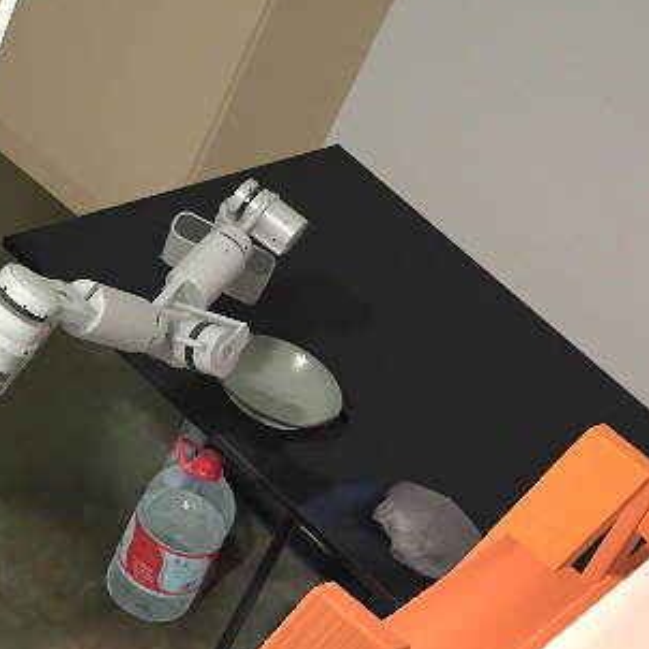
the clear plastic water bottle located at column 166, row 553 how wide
Approx. 0.17m
